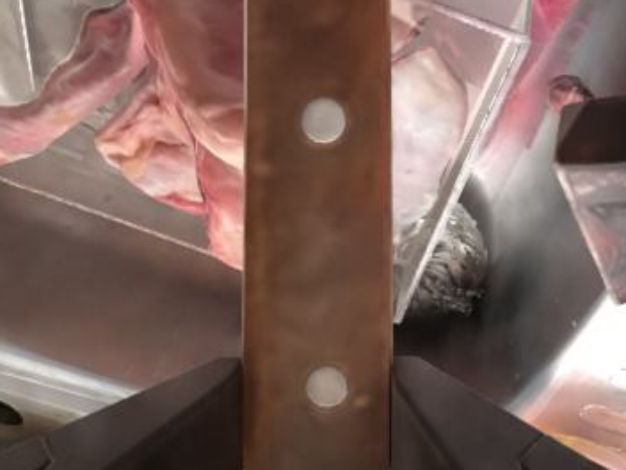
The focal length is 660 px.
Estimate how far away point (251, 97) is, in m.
0.085
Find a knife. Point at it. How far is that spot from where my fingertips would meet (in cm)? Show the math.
Where the fingertips would meet: at (333, 378), depth ≈ 9.7 cm
Knife: at (301, 18), depth ≈ 8.3 cm
Forward = object depth - fingertip depth = 8.3 - 9.7 = -1.4 cm
Right of the fingertips ≈ -0.3 cm
Down from the fingertips ≈ -4.6 cm
Straight-line distance = √(forward² + right² + down²) = √((-1.4)² + (-0.3)² + (-4.6)²) = 4.8 cm
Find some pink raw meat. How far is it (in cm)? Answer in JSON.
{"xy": [105, 59], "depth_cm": 34.4}
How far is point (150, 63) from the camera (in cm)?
32.8
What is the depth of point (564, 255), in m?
0.329
